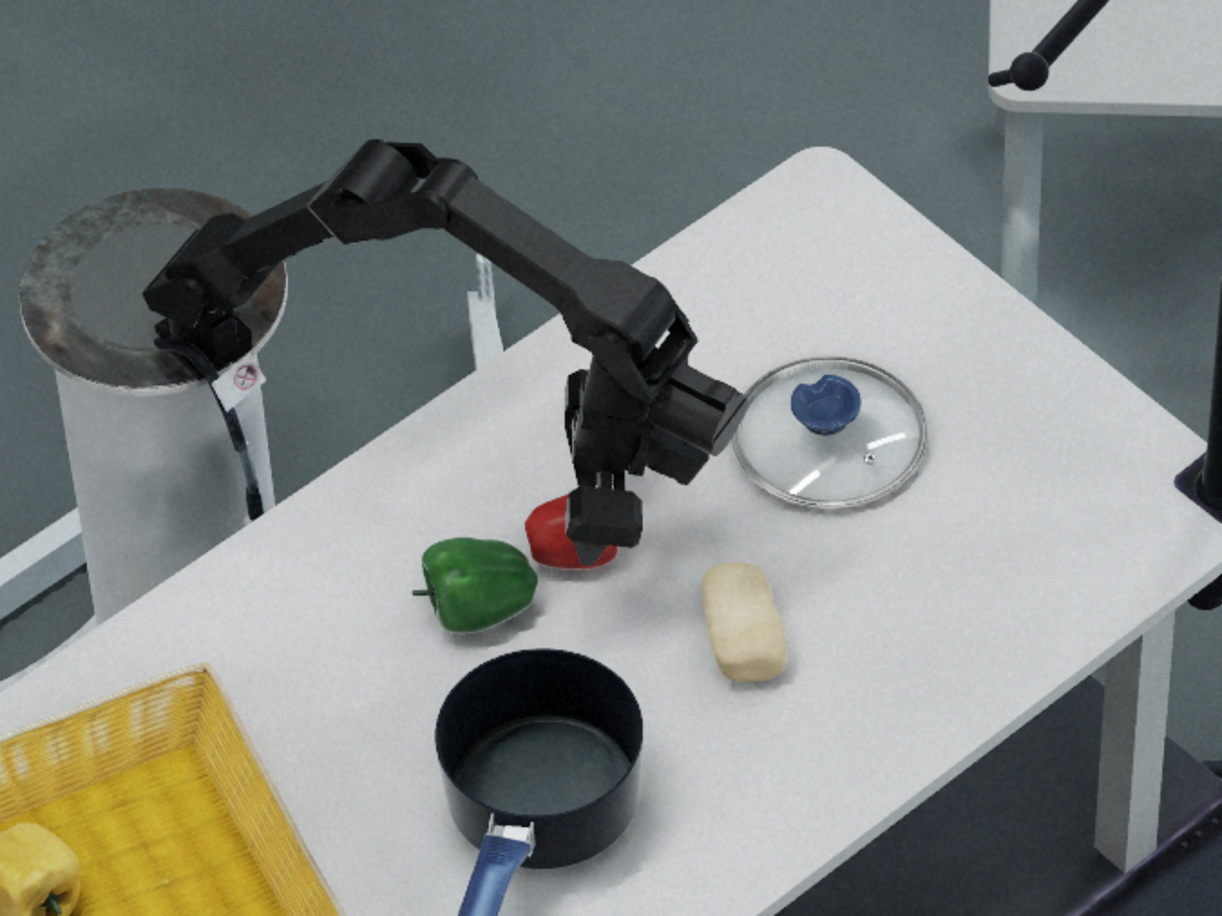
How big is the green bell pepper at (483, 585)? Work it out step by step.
Actual span ≈ 9.4 cm
Endpoints: (427, 585), (537, 585)
Span in pixels = 537 − 427 = 110 px
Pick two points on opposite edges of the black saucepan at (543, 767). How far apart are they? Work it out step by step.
Actual span ≈ 18.4 cm
Endpoints: (527, 650), (557, 868)
Span in pixels = √((557 − 527)² + (868 − 650)²) = 220 px
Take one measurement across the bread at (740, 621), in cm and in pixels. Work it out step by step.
Actual span ≈ 6.0 cm
Endpoints: (708, 628), (778, 614)
Span in pixels = √((778 − 708)² + (628 − 614)²) = 71 px
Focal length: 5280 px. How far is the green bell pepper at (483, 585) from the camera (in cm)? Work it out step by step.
Depth = focal length × actual span / span in pixels = 5280 × 9.4 / 110 = 451.2 cm
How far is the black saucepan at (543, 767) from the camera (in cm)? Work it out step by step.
Depth = focal length × actual span / span in pixels = 5280 × 18.4 / 220 = 441.6 cm
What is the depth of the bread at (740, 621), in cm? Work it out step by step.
Depth = focal length × actual span / span in pixels = 5280 × 6.0 / 71 = 446.2 cm
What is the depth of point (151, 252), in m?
4.777
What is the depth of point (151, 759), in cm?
438.2
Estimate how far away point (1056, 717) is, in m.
4.969
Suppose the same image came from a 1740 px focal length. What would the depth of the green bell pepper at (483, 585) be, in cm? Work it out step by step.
Depth = focal length × actual span / span in pixels = 1740 × 9.4 / 110 = 148.7 cm
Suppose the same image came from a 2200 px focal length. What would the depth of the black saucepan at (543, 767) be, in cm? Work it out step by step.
Depth = focal length × actual span / span in pixels = 2200 × 18.4 / 220 = 184.0 cm
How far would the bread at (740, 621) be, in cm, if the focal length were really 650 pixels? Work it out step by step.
Depth = focal length × actual span / span in pixels = 650 × 6.0 / 71 = 54.9 cm
